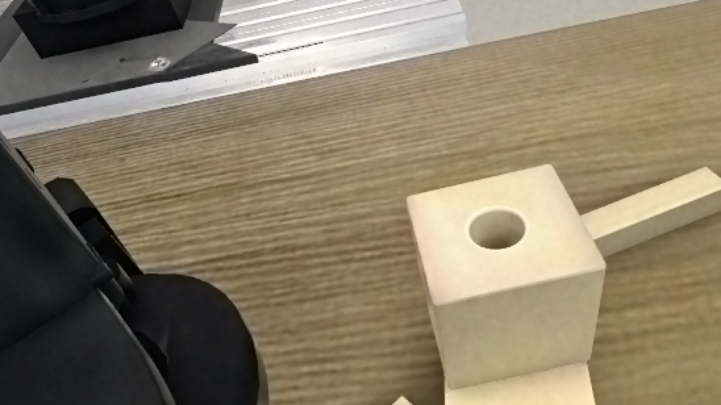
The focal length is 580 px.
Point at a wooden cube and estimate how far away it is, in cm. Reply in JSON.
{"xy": [540, 312], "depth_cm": 10.2}
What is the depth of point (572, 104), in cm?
22.4
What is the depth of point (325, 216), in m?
0.206
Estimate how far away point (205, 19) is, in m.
0.337
